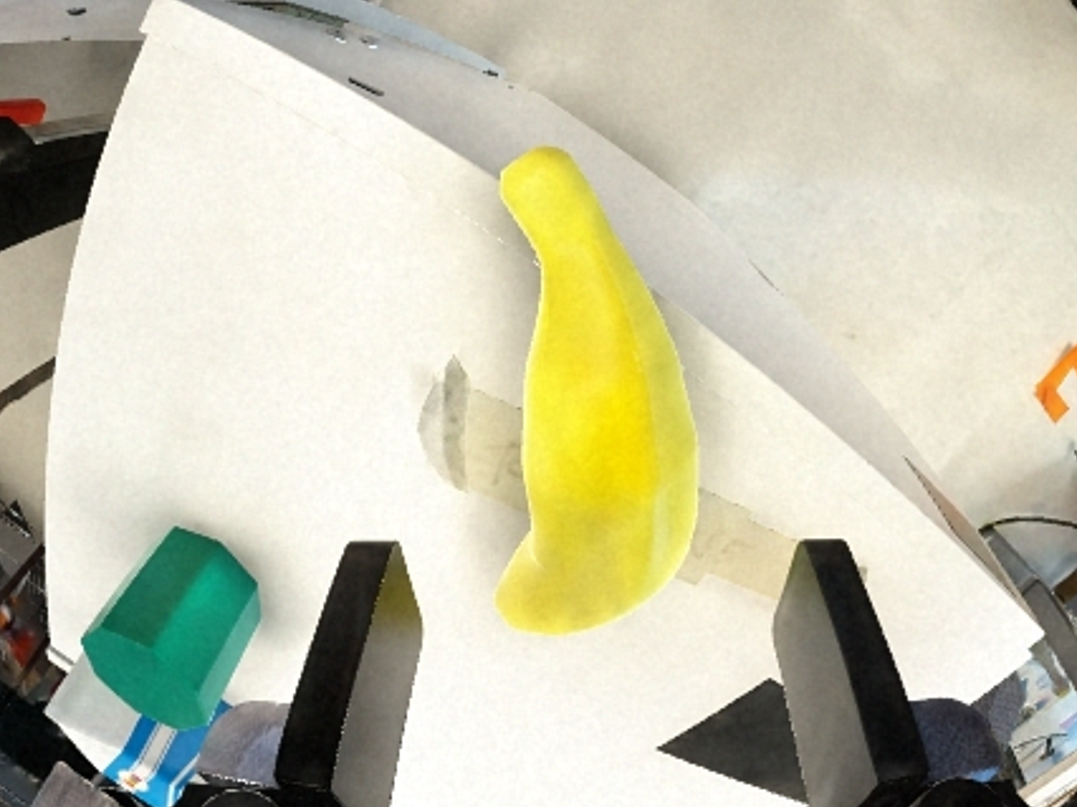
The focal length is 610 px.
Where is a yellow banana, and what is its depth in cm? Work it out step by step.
Pixel: (610, 540)
Endpoints: (523, 389), (687, 392)
Span in the image = sqrt((687 - 523)**2 + (392 - 389)**2) = 164 px
Real span ~ 2.6 cm
Distance = focal length * real span / span in the image = 610 * 2.6 / 164 = 9.7 cm
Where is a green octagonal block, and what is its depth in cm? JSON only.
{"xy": [200, 598], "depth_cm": 12.9}
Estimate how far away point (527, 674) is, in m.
0.165
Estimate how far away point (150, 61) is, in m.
0.081
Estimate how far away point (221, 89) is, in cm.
8.6
